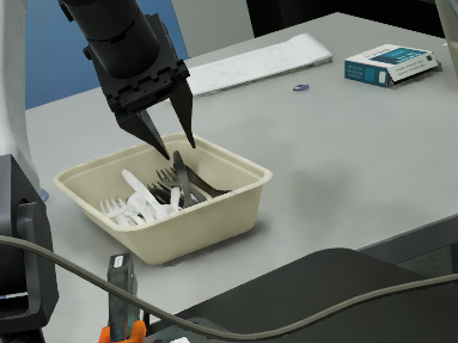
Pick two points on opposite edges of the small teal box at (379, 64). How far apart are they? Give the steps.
True size ≈ 9.6 cm
Edge pixels: (345, 59), (425, 73)
Size in the image = sqrt((425 - 345)^2 + (73 - 59)^2) = 81 px
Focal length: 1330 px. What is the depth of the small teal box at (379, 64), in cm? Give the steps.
Depth = focal length * true size / size in the image = 1330 * 9.6 / 81 = 157.6 cm
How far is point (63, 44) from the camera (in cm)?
205.1
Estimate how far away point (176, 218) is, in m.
1.131
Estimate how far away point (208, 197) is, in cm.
127.5
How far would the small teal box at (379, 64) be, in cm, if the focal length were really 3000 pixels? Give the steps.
Depth = focal length * true size / size in the image = 3000 * 9.6 / 81 = 355.6 cm
